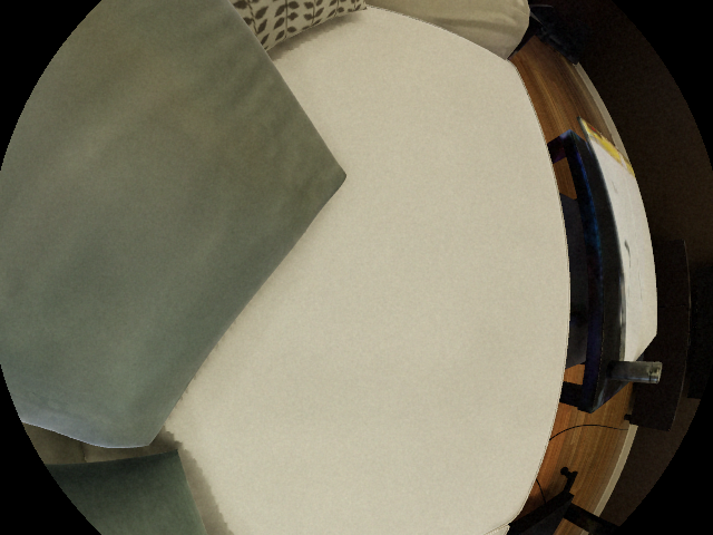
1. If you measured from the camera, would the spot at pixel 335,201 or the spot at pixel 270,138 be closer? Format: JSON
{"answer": "spot at pixel 270,138"}
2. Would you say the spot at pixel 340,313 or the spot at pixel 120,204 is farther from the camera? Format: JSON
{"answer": "spot at pixel 340,313"}
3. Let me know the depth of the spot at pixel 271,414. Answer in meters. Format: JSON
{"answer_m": 0.182}
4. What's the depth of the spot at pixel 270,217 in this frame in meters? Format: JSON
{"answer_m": 0.138}
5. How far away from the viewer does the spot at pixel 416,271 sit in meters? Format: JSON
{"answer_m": 0.219}
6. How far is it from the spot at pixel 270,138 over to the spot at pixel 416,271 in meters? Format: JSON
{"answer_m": 0.158}
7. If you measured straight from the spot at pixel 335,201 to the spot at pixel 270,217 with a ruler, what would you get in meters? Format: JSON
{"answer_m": 0.090}
